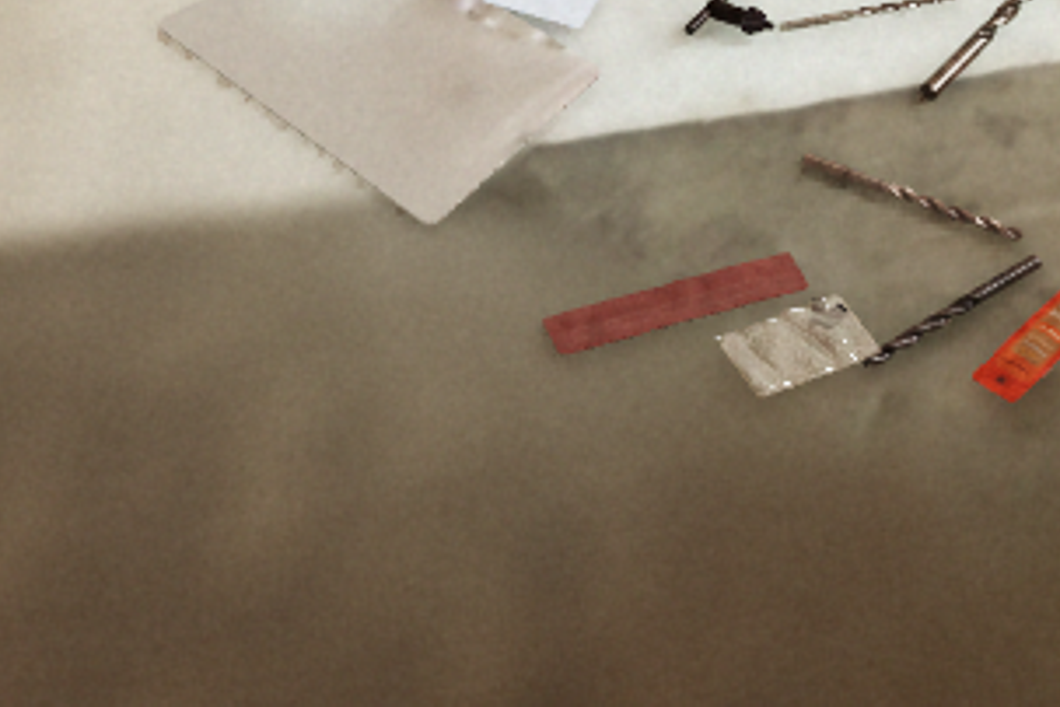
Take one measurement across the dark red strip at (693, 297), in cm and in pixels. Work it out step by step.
Actual size ≈ 11.7 cm
Edge pixels: (549, 337), (797, 269)
Size in the image = √((797 − 549)² + (337 − 269)²) = 257 px
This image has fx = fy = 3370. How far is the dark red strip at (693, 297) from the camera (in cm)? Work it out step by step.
Distance from the camera = focal length × actual size ÷ size in the image = 3370 × 11.7 ÷ 257 = 153.4 cm
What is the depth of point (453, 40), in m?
1.599
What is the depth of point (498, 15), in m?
1.611
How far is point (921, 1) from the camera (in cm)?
161.4
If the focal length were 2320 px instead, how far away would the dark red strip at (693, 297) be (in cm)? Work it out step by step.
Distance from the camera = focal length × actual size ÷ size in the image = 2320 × 11.7 ÷ 257 = 105.6 cm
